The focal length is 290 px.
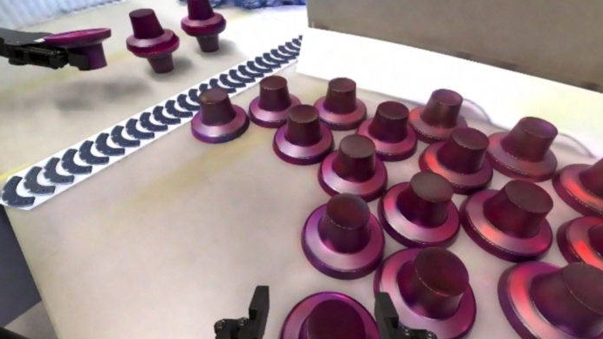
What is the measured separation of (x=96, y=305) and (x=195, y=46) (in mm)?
481

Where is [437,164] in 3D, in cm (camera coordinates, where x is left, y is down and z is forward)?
(-15.0, -0.6, 32.5)

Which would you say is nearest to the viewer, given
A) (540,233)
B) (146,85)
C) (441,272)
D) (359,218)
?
(441,272)

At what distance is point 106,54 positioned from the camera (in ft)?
1.792

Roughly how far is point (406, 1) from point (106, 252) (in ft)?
1.416

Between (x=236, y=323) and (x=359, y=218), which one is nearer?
(x=236, y=323)

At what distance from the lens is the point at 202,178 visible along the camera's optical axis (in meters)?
0.332

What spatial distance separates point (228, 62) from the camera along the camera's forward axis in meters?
0.520

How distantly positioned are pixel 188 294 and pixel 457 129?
30.7 cm

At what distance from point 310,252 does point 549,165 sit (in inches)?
11.13

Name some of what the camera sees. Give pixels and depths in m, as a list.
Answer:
- white backing strip (61, 171): 0.339 m

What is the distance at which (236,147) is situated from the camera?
366 millimetres

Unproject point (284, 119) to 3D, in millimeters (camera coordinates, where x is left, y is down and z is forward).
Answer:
(23, -66, 388)

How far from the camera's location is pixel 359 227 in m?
0.234

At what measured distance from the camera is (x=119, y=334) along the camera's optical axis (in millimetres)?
225

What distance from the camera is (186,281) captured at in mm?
253

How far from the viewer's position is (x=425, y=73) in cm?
40.0

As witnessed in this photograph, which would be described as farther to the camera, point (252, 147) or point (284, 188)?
point (252, 147)
